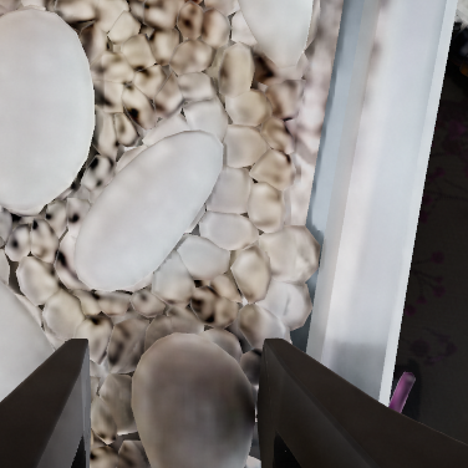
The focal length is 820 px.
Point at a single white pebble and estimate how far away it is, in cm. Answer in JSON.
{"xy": [128, 213], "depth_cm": 12.7}
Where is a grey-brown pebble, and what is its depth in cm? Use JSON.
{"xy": [202, 447], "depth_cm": 12.3}
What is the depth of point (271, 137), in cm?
12.8
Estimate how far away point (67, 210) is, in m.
0.136
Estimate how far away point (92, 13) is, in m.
0.133
